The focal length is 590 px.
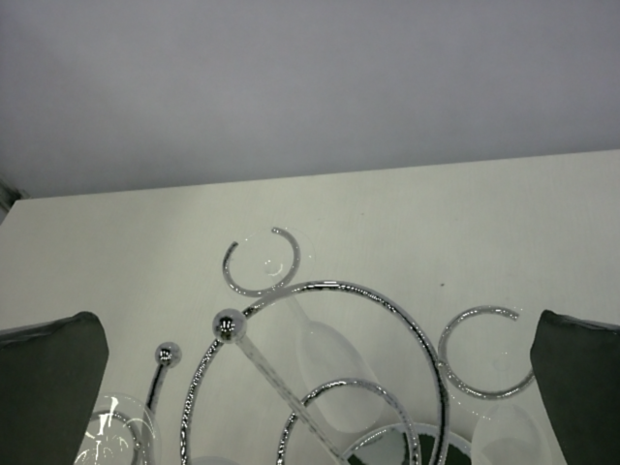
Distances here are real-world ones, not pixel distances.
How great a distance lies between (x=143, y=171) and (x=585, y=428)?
823 millimetres

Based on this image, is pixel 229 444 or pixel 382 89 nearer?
pixel 229 444

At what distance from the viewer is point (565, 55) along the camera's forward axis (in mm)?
582

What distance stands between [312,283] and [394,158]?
0.441 m

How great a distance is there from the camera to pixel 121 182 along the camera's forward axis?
2.925 feet

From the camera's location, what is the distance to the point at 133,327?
26.65 inches

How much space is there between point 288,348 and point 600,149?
0.413 metres

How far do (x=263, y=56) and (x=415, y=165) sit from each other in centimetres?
23.1

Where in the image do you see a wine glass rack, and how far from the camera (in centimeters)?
[416, 450], 31.5 centimeters

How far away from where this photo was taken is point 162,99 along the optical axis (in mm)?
736

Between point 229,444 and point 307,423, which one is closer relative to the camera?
point 307,423

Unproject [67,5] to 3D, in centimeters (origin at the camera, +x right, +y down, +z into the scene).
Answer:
(-26.6, -24.9, 64.9)

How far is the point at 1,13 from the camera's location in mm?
675

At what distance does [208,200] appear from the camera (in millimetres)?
774

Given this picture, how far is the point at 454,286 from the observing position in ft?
1.901

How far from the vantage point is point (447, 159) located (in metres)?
0.724

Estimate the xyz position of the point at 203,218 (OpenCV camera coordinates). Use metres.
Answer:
(-0.135, -0.018, 0.755)

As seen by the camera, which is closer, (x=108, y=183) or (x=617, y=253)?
(x=617, y=253)
